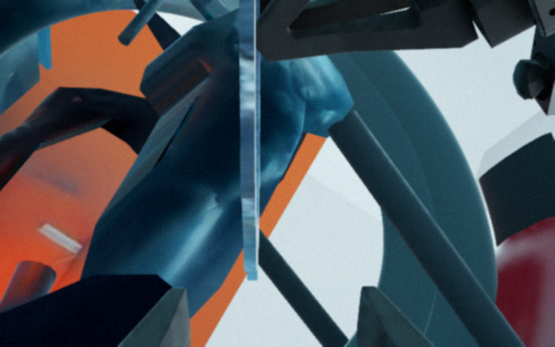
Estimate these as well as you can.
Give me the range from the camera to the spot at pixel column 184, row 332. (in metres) Estimated at 0.106 metres.
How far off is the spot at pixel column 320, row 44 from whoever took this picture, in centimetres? About 20.5 centimetres.
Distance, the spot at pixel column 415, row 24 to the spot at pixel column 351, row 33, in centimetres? Roughly 2.3 centimetres in a straight line.
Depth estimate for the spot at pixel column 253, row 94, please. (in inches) About 4.5 inches from the camera.
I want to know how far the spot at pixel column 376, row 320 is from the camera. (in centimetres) Looks like 9.3 centimetres.
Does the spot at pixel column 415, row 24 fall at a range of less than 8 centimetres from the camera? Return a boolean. false
